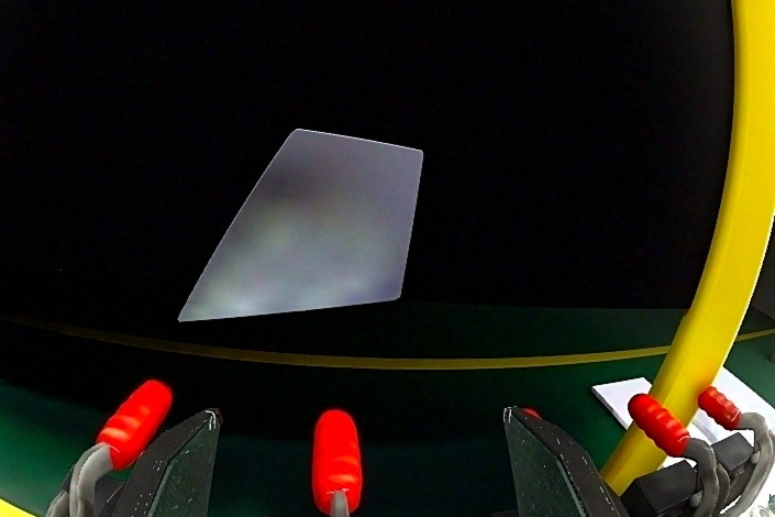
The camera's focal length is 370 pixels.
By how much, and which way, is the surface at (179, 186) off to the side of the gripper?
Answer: 81 millimeters to the left.
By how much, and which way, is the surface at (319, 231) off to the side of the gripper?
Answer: 18 millimeters to the left.
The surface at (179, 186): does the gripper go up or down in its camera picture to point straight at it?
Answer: Up.
